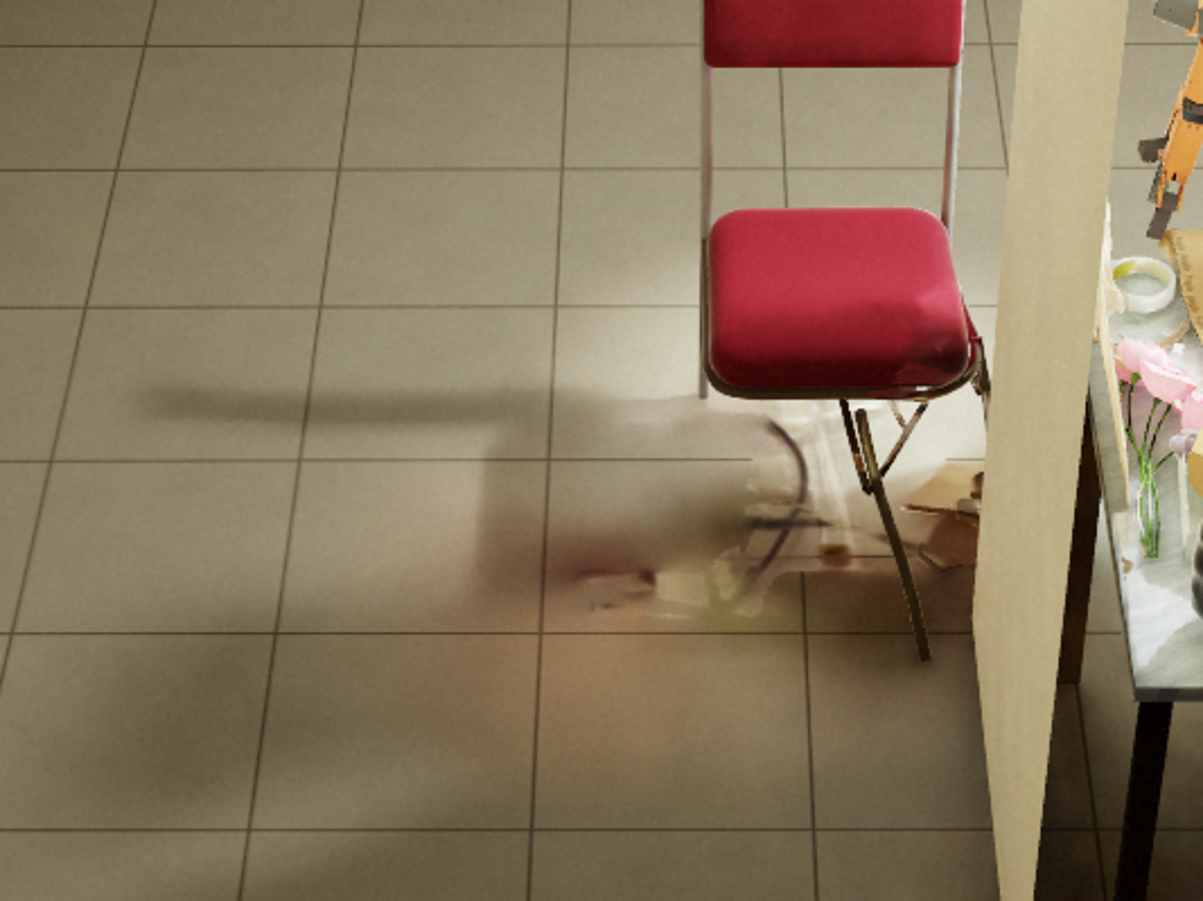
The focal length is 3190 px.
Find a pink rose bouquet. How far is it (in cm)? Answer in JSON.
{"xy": [1154, 375], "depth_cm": 405.3}
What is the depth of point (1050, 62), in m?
3.820
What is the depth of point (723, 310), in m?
4.711
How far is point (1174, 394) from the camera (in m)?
4.052
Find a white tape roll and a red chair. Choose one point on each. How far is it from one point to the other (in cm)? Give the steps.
White tape roll: at (1168, 278), depth ≈ 435.5 cm
Red chair: at (901, 296), depth ≈ 472.7 cm
Difference across the image ≈ 33.6 cm
Depth difference = 472.7 - 435.5 = 37.2 cm
Straight-line distance = sqrt(difference across the image^2 + depth difference^2) = sqrt(33.6^2 + 37.2^2) = 50.1 cm
